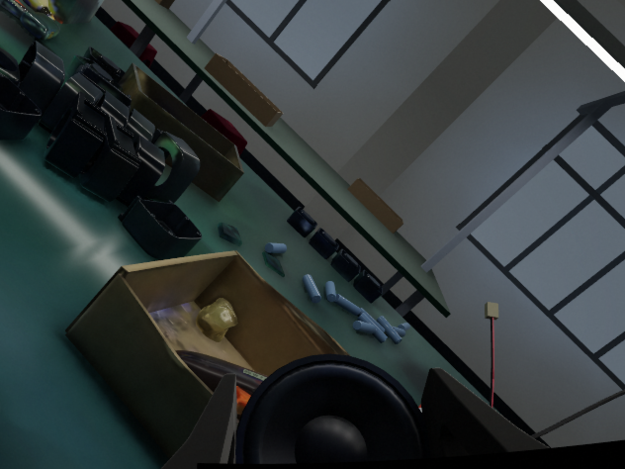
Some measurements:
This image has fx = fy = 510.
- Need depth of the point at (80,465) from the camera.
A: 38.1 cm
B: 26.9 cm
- B
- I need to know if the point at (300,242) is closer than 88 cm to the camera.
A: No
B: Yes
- A
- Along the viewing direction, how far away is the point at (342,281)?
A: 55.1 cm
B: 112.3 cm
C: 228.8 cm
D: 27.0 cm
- B
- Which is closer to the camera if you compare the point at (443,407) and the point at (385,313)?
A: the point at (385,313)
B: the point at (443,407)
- B
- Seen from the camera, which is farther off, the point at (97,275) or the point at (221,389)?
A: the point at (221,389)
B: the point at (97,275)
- B
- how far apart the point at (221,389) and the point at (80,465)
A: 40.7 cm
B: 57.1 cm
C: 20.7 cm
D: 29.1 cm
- C
